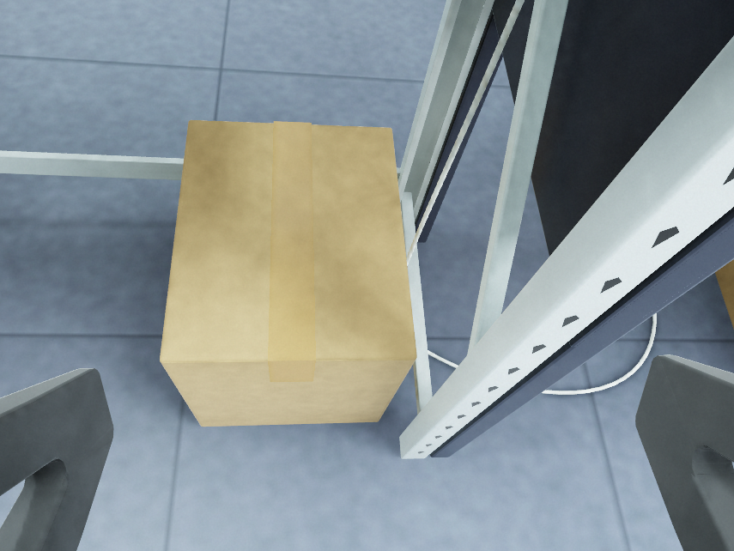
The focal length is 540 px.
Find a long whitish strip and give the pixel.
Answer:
(461, 135)

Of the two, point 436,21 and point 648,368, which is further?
point 436,21

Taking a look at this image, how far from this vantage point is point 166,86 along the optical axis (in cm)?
106.9

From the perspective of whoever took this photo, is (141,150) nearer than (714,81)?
No

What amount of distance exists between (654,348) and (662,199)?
2.592ft

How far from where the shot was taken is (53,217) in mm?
898

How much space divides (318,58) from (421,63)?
0.22m

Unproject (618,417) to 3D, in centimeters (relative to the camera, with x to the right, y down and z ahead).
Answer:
(39.6, 22.4, 85.5)

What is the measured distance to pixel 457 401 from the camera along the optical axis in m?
0.52

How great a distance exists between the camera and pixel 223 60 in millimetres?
1122

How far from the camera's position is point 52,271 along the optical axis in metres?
0.85

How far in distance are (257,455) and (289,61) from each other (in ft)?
2.65

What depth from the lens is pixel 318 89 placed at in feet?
3.66

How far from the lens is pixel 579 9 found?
0.40 metres

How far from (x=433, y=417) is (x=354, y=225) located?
237mm

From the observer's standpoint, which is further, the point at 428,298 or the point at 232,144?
the point at 428,298

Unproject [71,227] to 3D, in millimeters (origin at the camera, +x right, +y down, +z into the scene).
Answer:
(-494, -81, 894)

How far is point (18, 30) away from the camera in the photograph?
42.98 inches
